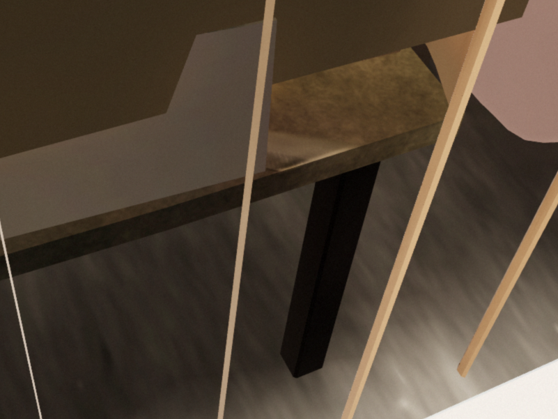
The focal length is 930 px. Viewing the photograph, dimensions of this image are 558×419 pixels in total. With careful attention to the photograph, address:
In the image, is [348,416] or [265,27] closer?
[265,27]

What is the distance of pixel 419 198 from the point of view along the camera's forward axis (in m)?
0.926

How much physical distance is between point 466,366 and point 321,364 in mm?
211

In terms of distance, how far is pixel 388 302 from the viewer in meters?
1.060

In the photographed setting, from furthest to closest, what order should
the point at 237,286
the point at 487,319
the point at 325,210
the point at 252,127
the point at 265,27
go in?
1. the point at 487,319
2. the point at 325,210
3. the point at 237,286
4. the point at 252,127
5. the point at 265,27

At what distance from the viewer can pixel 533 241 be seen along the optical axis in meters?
1.118

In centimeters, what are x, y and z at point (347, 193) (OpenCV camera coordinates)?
(7.5, -1.8, 102.8)

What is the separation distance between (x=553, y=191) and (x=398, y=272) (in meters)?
0.205

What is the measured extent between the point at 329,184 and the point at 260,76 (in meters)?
0.373

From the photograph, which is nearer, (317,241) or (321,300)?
(317,241)

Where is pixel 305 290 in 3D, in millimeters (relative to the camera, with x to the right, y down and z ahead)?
(34, 104, 1199)

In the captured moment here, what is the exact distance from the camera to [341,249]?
1118mm

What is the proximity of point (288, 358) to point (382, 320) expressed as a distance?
286 millimetres

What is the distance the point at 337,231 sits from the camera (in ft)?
3.546

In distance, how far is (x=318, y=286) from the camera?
116.3cm

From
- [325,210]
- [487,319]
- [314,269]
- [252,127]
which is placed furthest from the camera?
[487,319]

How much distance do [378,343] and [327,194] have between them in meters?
0.205

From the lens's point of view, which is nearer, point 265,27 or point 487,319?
point 265,27

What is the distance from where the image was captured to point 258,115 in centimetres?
70.1

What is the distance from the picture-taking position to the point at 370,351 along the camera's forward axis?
1145 millimetres

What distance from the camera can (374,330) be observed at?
1117 millimetres

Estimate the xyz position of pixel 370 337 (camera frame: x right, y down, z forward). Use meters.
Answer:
(0.112, 0.156, 1.133)
